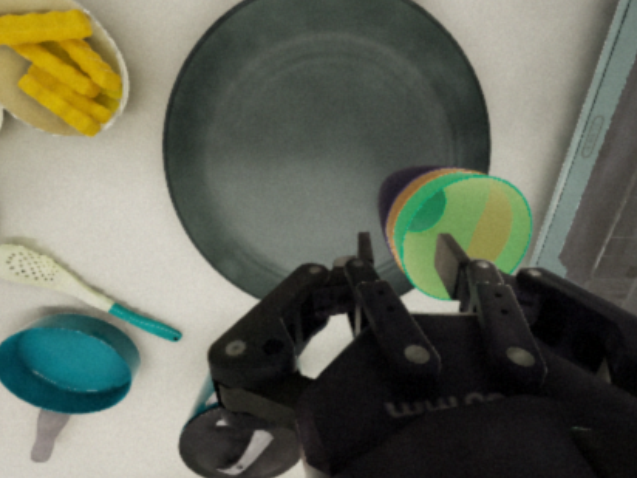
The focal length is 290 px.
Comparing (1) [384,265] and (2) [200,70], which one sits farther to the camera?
(1) [384,265]

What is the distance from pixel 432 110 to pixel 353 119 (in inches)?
2.62

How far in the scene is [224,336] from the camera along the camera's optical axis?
86mm

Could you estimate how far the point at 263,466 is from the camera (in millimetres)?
271

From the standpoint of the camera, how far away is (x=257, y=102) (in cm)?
23.3

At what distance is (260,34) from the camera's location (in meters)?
0.209

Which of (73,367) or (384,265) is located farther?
(73,367)

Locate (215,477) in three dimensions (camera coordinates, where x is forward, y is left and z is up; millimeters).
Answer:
(281, 96, -227)

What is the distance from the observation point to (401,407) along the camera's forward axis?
6.3 centimetres

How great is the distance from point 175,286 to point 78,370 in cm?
15.0

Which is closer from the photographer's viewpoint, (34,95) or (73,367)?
(34,95)

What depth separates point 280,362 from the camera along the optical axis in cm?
7.7

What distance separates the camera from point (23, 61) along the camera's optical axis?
0.214 metres

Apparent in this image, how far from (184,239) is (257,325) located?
8.60 inches

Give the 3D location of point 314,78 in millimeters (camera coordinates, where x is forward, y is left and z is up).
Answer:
(227, 1, 123)

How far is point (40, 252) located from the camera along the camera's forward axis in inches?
11.04

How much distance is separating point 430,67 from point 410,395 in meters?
0.236
